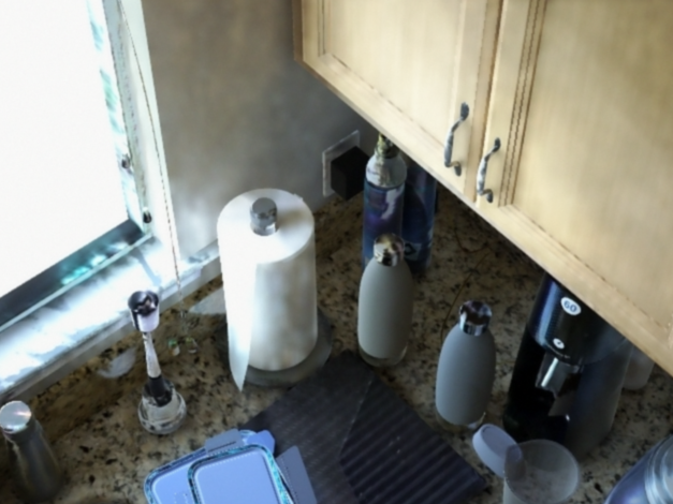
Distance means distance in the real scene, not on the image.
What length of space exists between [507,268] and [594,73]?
35.88 inches

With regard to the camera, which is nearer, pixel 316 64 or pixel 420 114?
pixel 420 114

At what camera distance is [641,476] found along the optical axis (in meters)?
1.830

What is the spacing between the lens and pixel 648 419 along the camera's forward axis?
2.034m

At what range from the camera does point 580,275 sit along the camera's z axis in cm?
152.8

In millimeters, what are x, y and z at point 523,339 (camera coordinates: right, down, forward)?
(264, 124, 1858)

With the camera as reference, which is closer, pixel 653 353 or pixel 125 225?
pixel 653 353

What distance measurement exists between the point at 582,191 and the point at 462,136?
18.6 centimetres

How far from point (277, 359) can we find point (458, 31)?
0.741 meters

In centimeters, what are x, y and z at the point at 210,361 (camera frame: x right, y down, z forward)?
(-20.1, 17.6, 209.7)

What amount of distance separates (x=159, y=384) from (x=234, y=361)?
0.428 ft

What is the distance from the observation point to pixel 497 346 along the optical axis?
211.6cm

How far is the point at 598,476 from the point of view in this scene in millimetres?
1974

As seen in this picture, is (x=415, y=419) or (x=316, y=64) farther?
(x=415, y=419)

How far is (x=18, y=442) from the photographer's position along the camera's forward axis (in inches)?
72.01

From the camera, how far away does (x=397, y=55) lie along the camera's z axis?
1.606 m

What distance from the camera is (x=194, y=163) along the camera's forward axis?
1.839 meters
